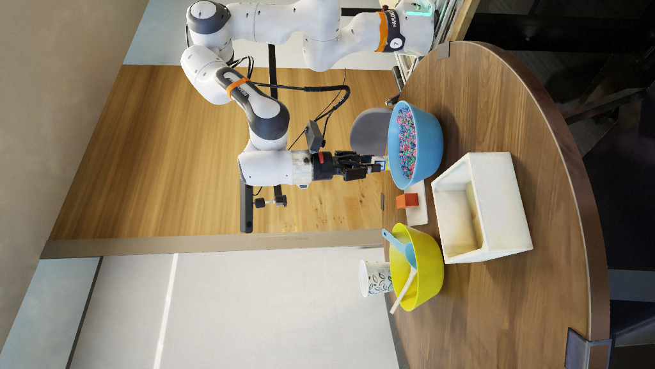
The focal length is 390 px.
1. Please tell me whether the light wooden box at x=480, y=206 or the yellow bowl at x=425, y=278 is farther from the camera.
yellow bowl
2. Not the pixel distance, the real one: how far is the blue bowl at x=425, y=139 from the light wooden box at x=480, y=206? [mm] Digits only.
226
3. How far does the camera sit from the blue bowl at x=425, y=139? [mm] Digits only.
692
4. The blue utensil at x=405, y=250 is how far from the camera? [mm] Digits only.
807
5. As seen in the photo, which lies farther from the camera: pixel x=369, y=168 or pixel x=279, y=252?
pixel x=279, y=252
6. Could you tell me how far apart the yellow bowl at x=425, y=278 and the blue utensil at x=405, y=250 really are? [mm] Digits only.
104
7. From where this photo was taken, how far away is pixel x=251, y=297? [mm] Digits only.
2258
